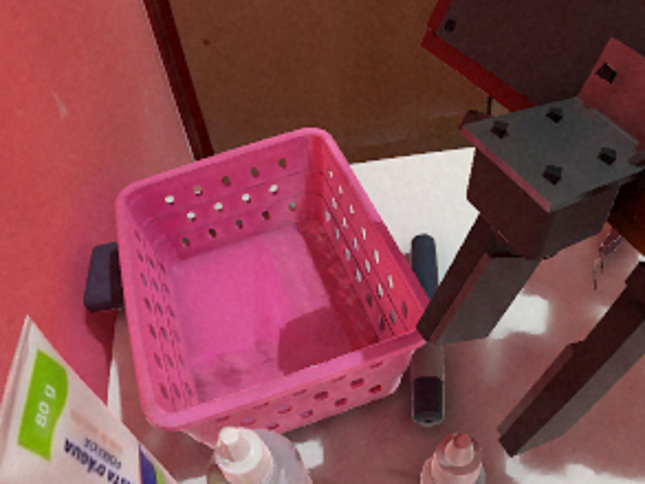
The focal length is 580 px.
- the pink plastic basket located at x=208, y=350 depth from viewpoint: 12 in
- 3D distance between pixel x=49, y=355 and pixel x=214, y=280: 7 in
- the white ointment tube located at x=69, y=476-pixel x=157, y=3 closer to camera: The white ointment tube located at x=69, y=476
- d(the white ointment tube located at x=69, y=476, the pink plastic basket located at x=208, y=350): 6 in
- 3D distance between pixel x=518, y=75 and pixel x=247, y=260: 9 in
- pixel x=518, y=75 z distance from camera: 6 in
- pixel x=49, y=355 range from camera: 7 in
